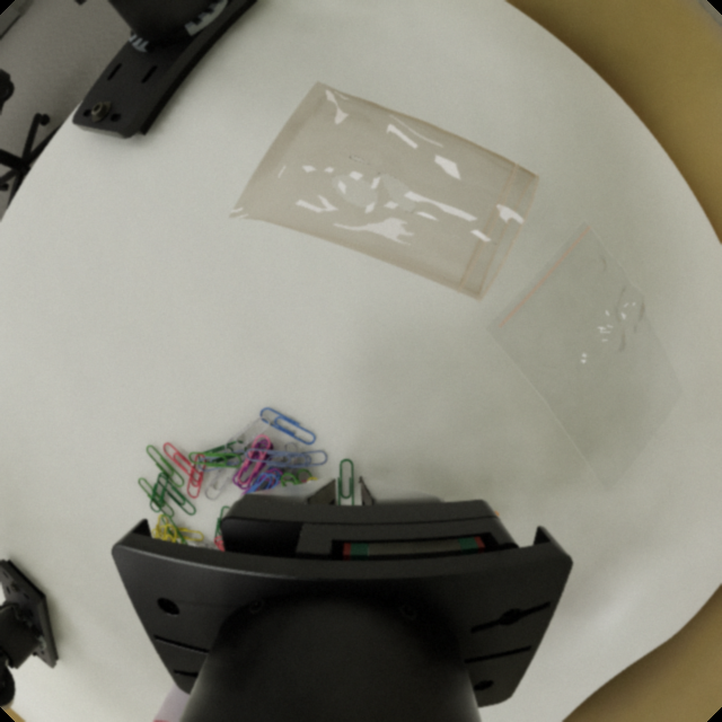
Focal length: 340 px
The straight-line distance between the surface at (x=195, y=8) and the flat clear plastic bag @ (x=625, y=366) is 14 inches.
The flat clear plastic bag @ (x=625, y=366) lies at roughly 7 inches from the camera.
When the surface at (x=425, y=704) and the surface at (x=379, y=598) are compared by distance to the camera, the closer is the surface at (x=425, y=704).
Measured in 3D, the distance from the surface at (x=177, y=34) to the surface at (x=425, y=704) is 12 inches.
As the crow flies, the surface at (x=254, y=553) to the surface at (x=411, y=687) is 2 inches.
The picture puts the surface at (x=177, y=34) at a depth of 5 inches.
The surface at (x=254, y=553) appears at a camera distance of 3 inches.
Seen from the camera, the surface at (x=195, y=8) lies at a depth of 4 inches.
